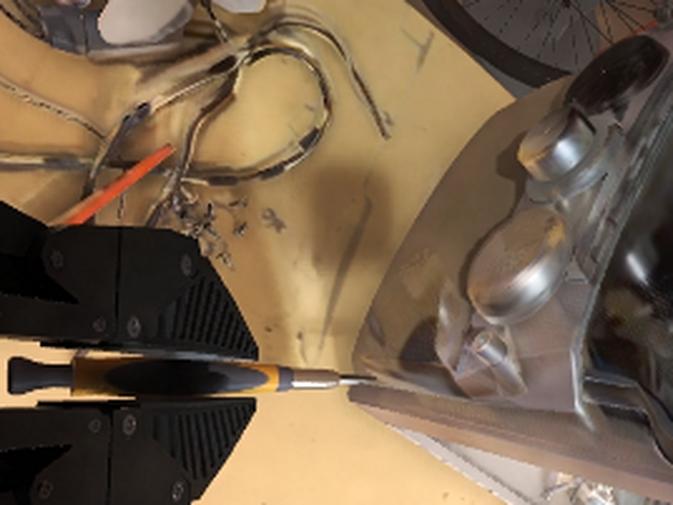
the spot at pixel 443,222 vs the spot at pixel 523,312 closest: the spot at pixel 523,312
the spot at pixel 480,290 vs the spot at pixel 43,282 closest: the spot at pixel 43,282
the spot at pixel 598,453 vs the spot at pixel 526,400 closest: the spot at pixel 598,453
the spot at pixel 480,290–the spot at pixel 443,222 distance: 5 in
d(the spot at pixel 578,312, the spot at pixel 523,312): 1 in
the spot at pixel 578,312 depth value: 10 in
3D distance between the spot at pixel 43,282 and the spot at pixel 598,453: 8 in
